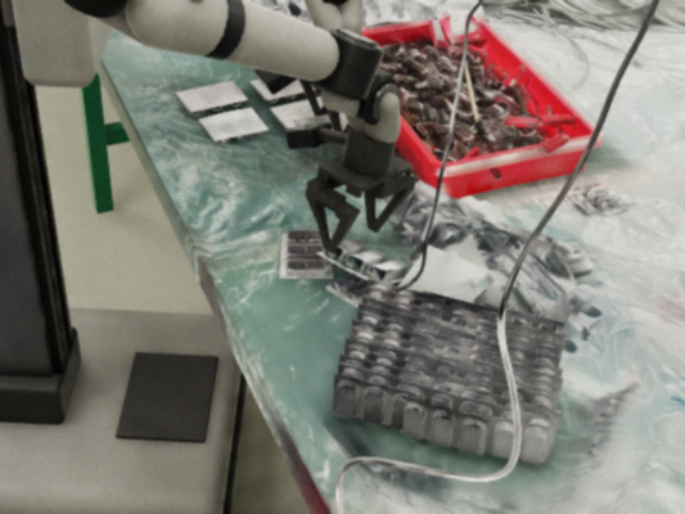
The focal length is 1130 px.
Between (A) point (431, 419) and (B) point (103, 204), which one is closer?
(A) point (431, 419)

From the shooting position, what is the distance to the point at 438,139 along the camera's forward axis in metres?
1.50

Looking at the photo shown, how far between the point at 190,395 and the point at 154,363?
0.10 metres

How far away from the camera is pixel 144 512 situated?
178.2cm

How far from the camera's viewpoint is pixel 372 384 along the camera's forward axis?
1140mm

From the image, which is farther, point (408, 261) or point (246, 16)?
point (408, 261)

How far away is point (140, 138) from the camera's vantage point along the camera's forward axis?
1.56 m

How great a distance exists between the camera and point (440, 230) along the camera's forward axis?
4.494ft

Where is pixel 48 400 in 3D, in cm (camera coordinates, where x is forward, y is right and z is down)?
(184.5, -48.2, 23.5)

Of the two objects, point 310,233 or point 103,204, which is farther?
point 103,204

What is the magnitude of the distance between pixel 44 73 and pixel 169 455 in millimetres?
697

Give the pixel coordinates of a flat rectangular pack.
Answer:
[198, 102]

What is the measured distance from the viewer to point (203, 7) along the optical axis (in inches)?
40.39

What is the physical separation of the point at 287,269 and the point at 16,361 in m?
0.69

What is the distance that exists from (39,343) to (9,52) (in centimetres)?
52.6

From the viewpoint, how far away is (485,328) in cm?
121.3

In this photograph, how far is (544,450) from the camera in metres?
1.13

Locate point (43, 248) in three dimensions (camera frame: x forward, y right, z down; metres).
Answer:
(1.692, -0.450, -0.013)
